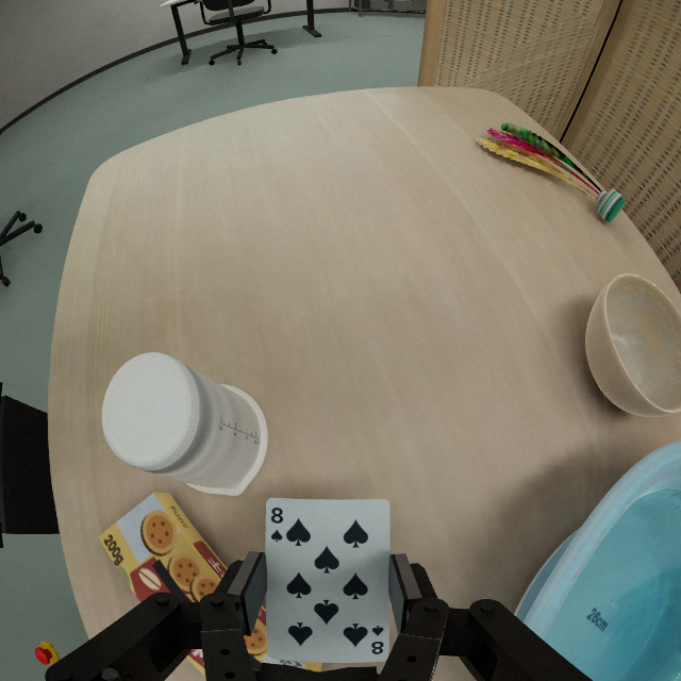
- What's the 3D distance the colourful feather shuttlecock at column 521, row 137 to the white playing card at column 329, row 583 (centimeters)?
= 48.5
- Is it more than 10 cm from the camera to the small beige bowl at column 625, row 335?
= yes
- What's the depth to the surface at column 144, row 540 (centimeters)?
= 15.6
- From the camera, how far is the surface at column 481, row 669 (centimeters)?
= 6.3
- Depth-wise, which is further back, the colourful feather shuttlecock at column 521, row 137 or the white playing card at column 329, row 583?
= colourful feather shuttlecock
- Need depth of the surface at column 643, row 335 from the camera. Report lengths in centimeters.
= 21.9
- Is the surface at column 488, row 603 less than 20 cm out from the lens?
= yes
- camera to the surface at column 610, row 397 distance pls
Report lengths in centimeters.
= 19.1
